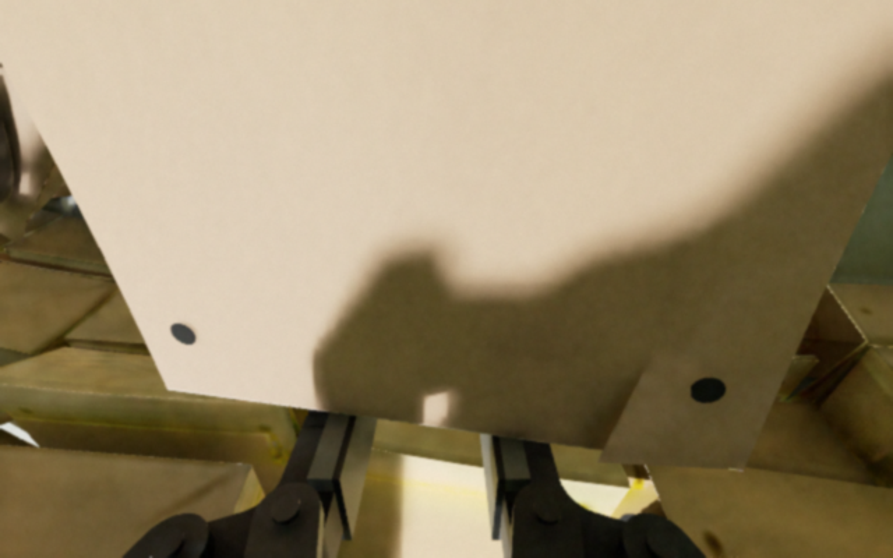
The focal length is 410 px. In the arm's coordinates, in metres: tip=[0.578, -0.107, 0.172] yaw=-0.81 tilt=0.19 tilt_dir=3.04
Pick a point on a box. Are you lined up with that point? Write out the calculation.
Box: pixel (878, 315)
Where the gripper would land: (481, 155)
Offset right in the image ≈ 0.213 m
Offset up in the image ≈ -0.047 m
Image right, in the arm's axes = (cos(yaw), sin(yaw)) = (cos(-0.81), sin(-0.81)) = (0.689, -0.724)
Image up, in the arm's axes = (-sin(yaw), cos(yaw)) = (0.724, 0.689)
Move = offset right × image right + offset up × image up = 0.213 × (0.689, -0.724) + (-0.047) × (0.724, 0.689) = (0.113, -0.187) m
New position = tip + move = (0.578, -0.107) + (0.113, -0.187) = (0.691, -0.294) m
Distance to move = √(0.113² + (-0.187)²) = 0.218 m
Lined up (within 0.02 m)? 0.218 ≥ 0.02, so no
